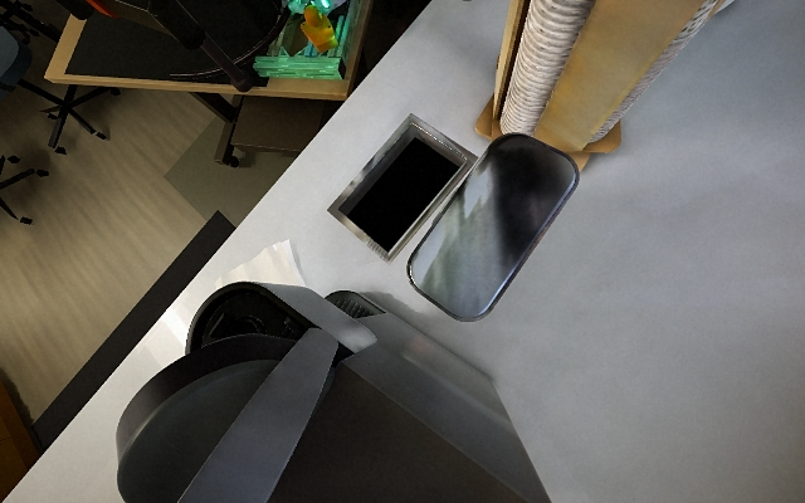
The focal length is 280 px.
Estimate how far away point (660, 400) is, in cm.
43.5
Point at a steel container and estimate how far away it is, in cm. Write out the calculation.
Location: (459, 248)
Endpoints: (435, 305), (547, 143)
Span in pixels = √((547 − 435)² + (305 − 143)²) = 197 px
True span ≈ 23.2 cm
Depth = focal length × true span / span in pixels = 280 × 23.2 / 197 = 33.0 cm
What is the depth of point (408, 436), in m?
0.192
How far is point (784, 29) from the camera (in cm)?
50.5
